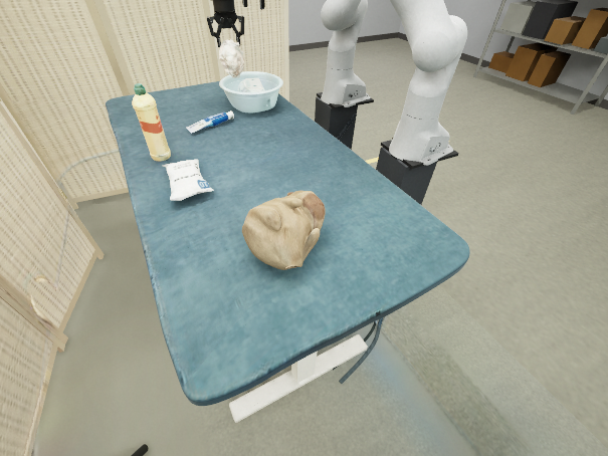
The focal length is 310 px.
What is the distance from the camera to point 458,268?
722mm

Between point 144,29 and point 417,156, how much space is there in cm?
149.4

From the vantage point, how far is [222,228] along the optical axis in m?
0.79

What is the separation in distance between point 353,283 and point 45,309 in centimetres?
128.4

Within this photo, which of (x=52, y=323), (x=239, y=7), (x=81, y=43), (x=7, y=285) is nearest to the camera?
(x=7, y=285)

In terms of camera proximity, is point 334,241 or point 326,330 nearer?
point 326,330

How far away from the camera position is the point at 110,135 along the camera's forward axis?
175.4 centimetres

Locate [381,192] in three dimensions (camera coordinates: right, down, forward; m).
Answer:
(0.227, -0.104, 0.915)

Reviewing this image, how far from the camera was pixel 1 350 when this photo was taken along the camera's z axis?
0.98 metres

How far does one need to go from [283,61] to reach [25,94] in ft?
4.74

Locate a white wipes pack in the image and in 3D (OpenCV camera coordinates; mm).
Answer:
[193,181], at (-309, -130, 864)

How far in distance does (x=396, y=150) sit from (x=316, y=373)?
906 mm

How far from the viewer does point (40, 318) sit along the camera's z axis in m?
1.20

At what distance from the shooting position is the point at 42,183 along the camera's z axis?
1.27 meters

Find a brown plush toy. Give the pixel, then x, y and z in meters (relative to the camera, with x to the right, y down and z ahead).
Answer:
(270, 222), at (-0.066, -0.011, 0.618)

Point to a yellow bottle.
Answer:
(164,153)

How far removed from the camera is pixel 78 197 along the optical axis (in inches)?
75.60

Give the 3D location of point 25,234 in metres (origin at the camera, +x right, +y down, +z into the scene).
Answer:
(-1.048, 0.025, 1.157)

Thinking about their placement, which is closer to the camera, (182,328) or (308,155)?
(182,328)

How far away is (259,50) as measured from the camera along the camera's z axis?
197.0 centimetres
